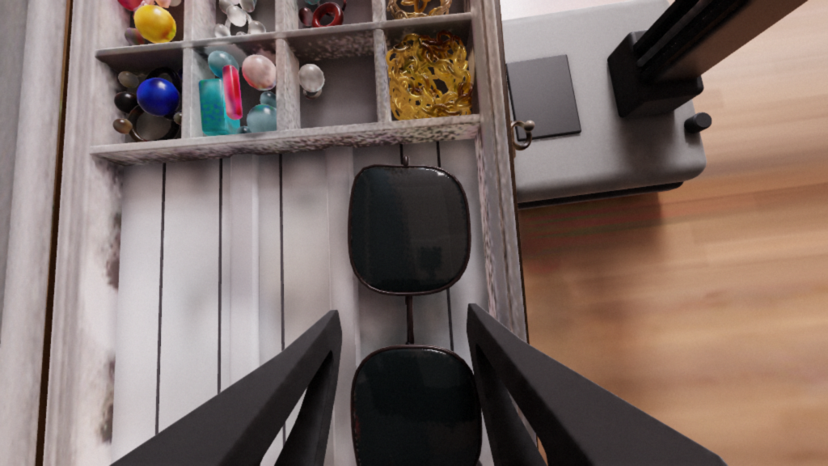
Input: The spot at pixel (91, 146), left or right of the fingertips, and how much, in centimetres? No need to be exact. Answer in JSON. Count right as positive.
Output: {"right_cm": -14}
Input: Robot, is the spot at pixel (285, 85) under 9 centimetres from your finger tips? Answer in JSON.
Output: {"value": false}
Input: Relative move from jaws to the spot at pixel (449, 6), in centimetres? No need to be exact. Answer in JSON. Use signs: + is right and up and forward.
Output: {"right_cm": 3, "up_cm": 12, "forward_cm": 9}
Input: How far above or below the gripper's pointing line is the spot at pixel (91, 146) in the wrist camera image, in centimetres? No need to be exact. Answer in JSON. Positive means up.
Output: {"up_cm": 6}
